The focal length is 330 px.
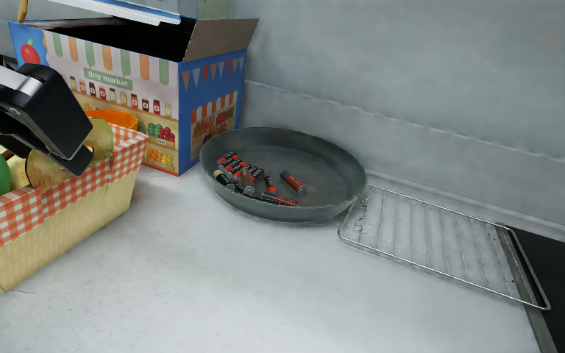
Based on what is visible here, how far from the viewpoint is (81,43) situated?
432 millimetres

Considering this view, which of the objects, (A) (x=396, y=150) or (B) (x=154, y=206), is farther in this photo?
(A) (x=396, y=150)

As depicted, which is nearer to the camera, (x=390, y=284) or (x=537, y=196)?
(x=390, y=284)

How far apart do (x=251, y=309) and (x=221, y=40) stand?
1.160 feet

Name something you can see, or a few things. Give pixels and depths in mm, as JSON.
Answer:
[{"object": "metal rack", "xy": [532, 271], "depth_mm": 391}, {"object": "battery", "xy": [292, 182], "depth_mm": 480}]

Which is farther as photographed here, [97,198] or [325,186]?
[325,186]

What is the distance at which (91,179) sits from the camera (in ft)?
1.01

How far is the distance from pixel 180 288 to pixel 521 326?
33.5cm

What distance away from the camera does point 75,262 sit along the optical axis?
31.6 centimetres

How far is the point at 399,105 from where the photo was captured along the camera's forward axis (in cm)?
53.9

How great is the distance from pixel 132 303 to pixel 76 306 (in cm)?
4.4

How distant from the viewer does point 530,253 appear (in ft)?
1.41

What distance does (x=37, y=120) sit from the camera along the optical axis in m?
0.17

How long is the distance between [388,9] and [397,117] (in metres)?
0.16

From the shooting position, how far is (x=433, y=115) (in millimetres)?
527

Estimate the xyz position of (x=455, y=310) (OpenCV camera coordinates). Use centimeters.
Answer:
(17.3, 13.5, 33.5)

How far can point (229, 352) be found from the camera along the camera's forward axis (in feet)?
0.86

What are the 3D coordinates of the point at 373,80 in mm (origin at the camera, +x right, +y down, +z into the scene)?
(146, -155, 537)
